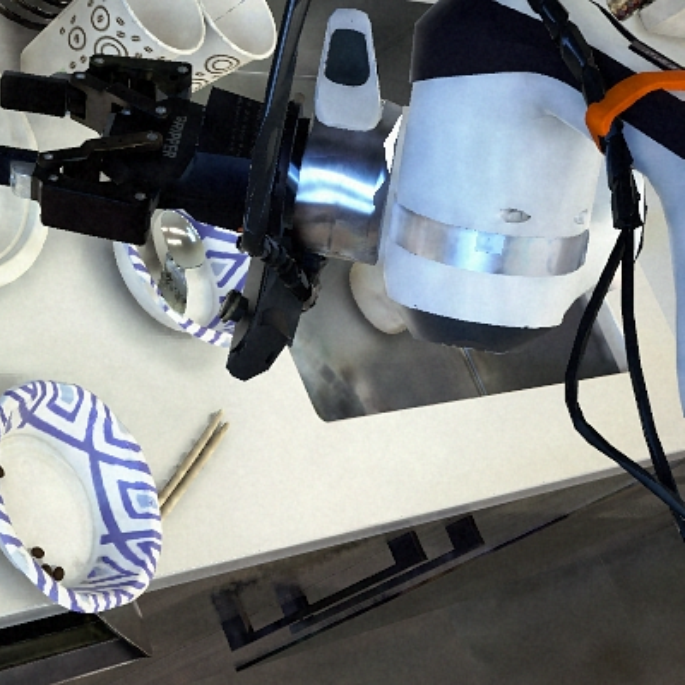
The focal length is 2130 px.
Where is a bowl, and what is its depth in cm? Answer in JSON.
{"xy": [88, 483], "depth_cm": 136.5}
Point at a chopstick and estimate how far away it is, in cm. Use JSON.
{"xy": [180, 475], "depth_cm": 144.3}
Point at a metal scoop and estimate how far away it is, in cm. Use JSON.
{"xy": [185, 247], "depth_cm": 156.5}
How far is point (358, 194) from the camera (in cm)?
110.4
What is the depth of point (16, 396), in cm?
129.7
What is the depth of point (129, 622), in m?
1.419
